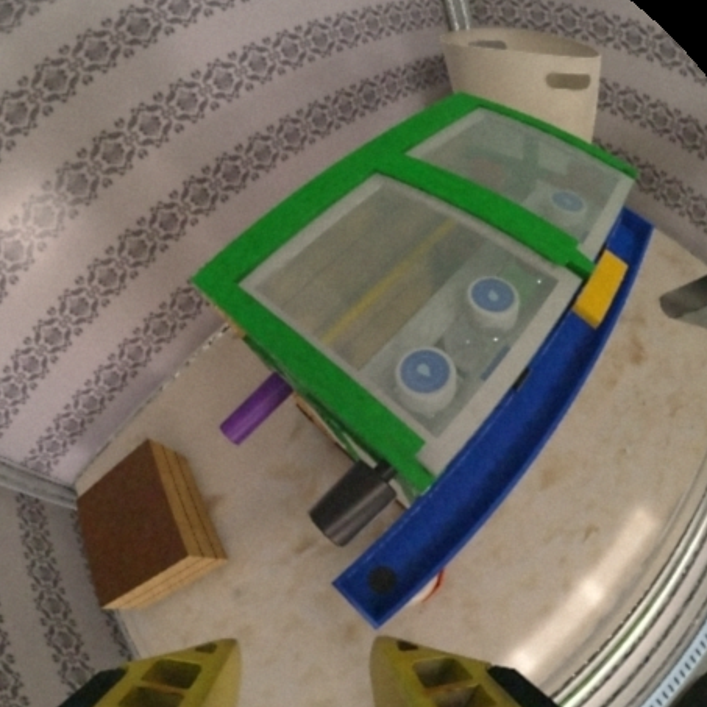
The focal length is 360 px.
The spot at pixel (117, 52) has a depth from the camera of 10.0 inches.
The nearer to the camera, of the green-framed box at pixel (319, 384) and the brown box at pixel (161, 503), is the green-framed box.
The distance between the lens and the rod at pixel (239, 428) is 8.2 inches.
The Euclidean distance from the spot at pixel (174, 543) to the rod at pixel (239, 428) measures 8.7 inches.
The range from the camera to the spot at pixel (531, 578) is 11.3 inches.
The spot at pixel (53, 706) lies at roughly 5.9 inches from the camera.
